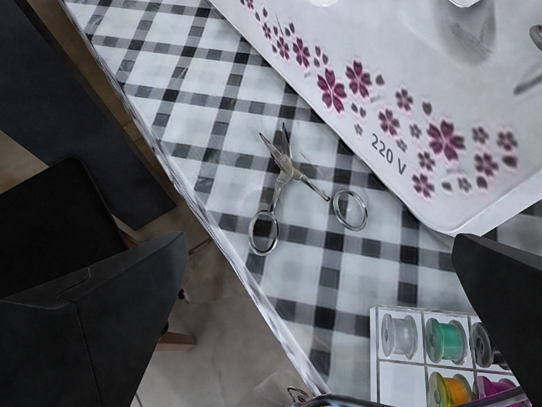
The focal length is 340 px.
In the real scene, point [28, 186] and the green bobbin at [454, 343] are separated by sixty-eight centimetres, point to point.
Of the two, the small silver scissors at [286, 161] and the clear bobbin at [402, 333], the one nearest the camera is the clear bobbin.
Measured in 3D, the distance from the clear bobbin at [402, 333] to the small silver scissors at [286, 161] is eleven centimetres.
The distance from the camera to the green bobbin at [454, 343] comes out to fifteen centimetres.
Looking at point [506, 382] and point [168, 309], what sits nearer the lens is point [168, 309].
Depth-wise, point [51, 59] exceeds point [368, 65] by thirty-four centimetres.
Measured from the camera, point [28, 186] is sixty centimetres away.
